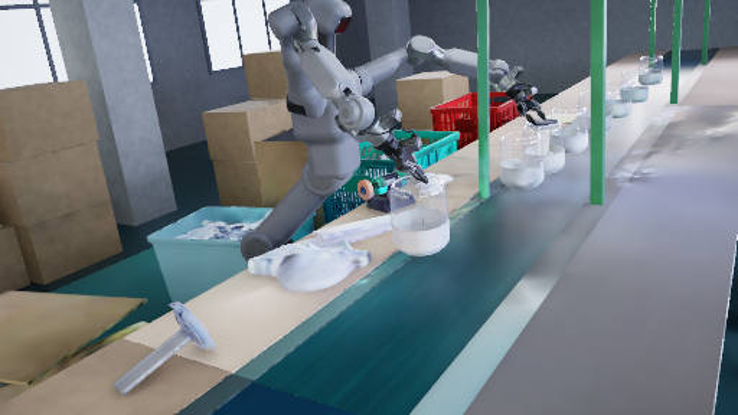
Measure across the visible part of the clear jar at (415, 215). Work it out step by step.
Real span ≈ 16.1 cm
Edges: (390, 218), (448, 213)
Span in pixels = sqrt((448 - 390)^2 + (218 - 213)^2) = 58 px
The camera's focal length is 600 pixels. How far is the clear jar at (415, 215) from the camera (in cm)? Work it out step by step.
Distance = focal length * real span / span in pixels = 600 * 16.1 / 58 = 166.6 cm
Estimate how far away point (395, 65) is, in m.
2.47
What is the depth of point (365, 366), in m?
1.24
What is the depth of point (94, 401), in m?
1.21
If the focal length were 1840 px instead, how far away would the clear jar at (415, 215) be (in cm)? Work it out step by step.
Distance = focal length * real span / span in pixels = 1840 * 16.1 / 58 = 510.8 cm
